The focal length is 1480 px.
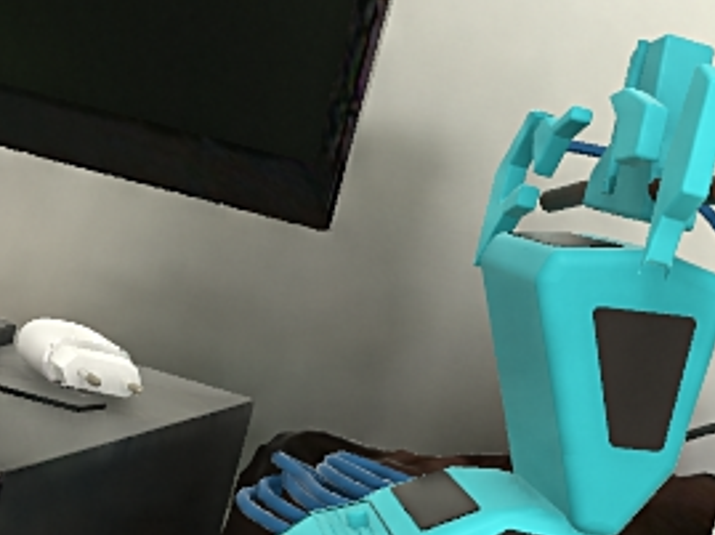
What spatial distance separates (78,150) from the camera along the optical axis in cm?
55.7

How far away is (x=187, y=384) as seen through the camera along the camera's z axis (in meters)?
0.70

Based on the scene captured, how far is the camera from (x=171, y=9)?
557 mm

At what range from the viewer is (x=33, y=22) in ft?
1.84

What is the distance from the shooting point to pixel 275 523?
540 millimetres

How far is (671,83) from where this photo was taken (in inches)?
16.84

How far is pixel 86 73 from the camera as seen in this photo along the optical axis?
1.834ft

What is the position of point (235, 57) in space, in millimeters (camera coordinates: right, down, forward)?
(-45, -77, 554)

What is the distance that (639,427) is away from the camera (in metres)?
0.40

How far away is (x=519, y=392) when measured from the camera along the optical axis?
43.9cm
